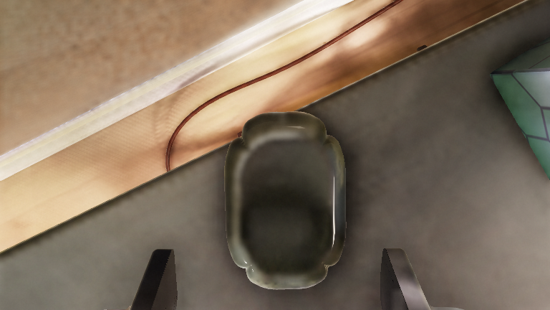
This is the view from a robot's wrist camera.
Find the distance between the small dark container at (288, 222) and the camera. Roughly is fine. Tell me briefly.
Answer:
18 centimeters or so.
Depth estimate for the lamp cord at (222, 94), please. Roughly is fine. Tell me briefly.
Answer:
Estimated at 85 centimeters.
Give the depth of the surface at (45, 90) relative to the camera. Roughly is fine. Answer in a sentence.
Answer:
Its depth is about 49 centimeters.
Need depth of the surface at (491, 142) from the camera. Roughly is fine. Tell me briefly.
Answer:
20 centimeters or so.
At what distance from the camera does the surface at (384, 45) appear? Roughly is fine. Tell me briefly.
Answer:
Looks like 85 centimeters.
Estimate the camera's range to the surface at (379, 56). Roughly is fine. Tell me briefly.
Answer:
Somewhere near 85 centimeters.
